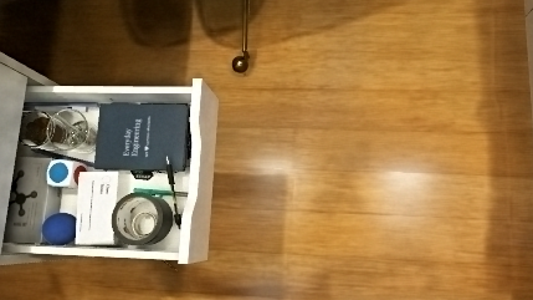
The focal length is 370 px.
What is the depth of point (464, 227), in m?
1.144
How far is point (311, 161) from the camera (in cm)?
121.8
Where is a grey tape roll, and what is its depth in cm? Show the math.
Pixel: (164, 223)
Opposite edges: (112, 218), (173, 218)
Apparent span = 173 - 112 = 61 px
True span ~ 10.9 cm
Distance = focal length * true span / apparent span = 370 * 10.9 / 61 = 66.1 cm
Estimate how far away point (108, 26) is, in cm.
135.9
